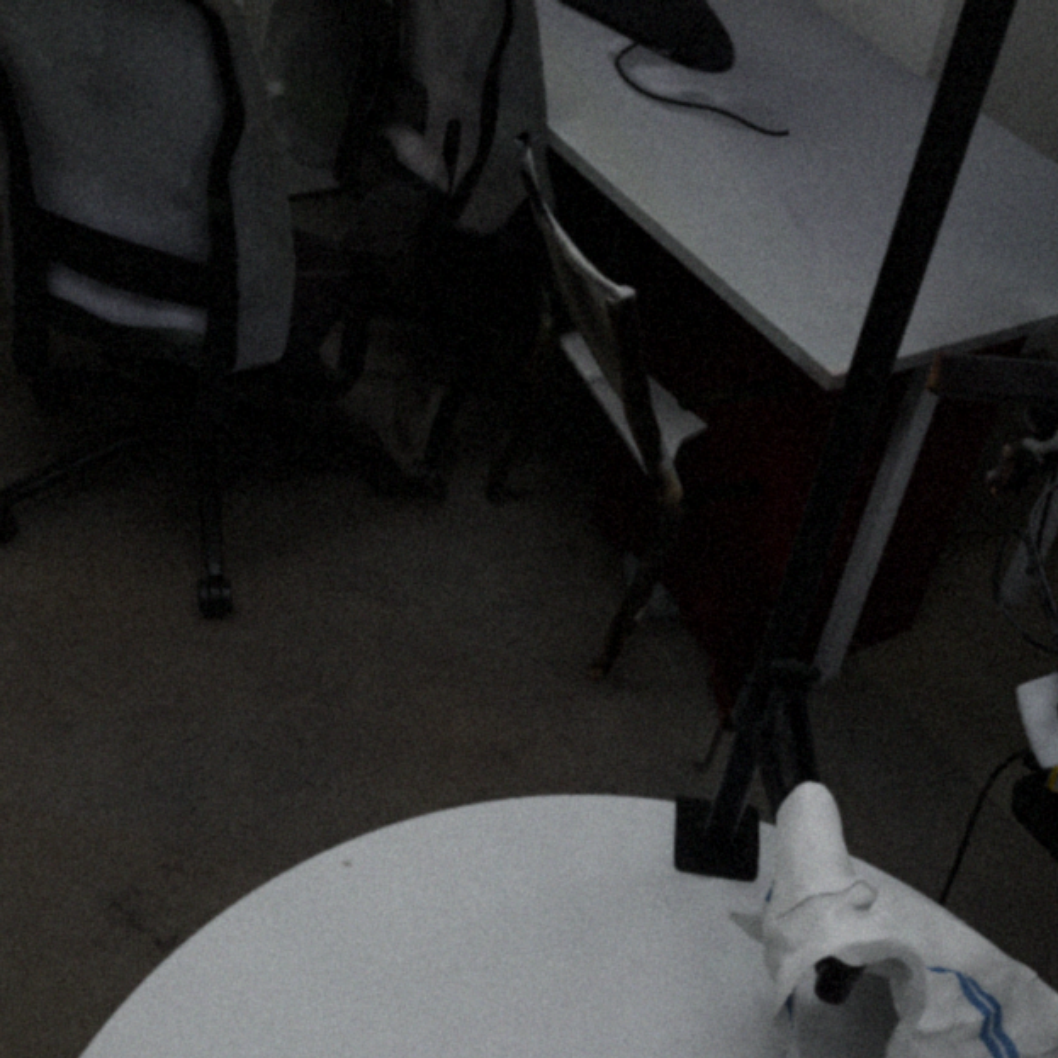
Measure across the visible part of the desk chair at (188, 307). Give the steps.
Physical size ~ 52.7 cm
Opposite edges: (13, 307), (371, 307)
Apparent size = 371 - 13 = 358 px
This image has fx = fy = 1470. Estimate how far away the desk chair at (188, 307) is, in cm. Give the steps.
Depth = focal length * physical size / apparent size = 1470 * 52.7 / 358 = 216.4 cm
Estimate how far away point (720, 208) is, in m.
2.137
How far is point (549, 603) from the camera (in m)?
2.542
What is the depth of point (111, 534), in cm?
248.7
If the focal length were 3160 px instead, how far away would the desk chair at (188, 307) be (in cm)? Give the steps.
Depth = focal length * physical size / apparent size = 3160 * 52.7 / 358 = 465.2 cm
